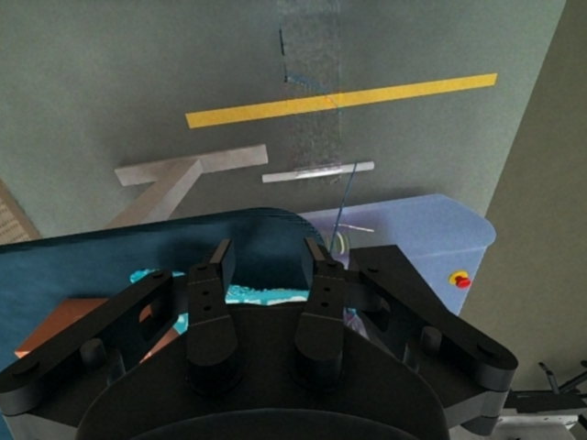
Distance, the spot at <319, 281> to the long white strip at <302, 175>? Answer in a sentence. The distance separating the spot at <319, 281> and the long white strip at <302, 175> is roughly 83.1cm.
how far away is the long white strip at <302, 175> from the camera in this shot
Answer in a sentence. The long white strip at <302, 175> appears at a camera distance of 89.7cm.
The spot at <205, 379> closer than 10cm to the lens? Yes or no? Yes
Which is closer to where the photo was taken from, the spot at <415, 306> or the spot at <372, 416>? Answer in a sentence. From the camera's viewpoint, the closer of the spot at <415, 306> and the spot at <372, 416> is the spot at <372, 416>.
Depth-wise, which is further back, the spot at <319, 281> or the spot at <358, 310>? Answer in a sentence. Between the spot at <319, 281> and the spot at <358, 310>, the more distant from the lens is the spot at <358, 310>.
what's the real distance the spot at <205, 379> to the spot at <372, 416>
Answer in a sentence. The distance from the spot at <205, 379> to the spot at <372, 416> is 3.7cm.
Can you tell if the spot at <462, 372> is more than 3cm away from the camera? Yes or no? Yes
